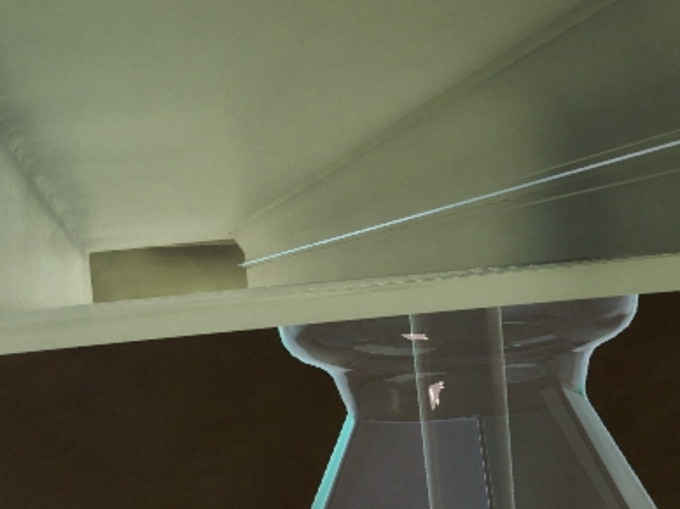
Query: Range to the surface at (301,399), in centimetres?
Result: Close to 60 centimetres.
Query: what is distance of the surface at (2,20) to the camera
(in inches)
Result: 3 inches, roughly.
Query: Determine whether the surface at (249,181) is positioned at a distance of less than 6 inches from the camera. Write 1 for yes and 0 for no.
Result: 0
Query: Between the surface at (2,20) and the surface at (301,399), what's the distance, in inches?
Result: That's roughly 20 inches.
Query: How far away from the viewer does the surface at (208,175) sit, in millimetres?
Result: The depth is 222 millimetres.
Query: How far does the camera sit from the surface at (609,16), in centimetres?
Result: I'd say 10 centimetres.
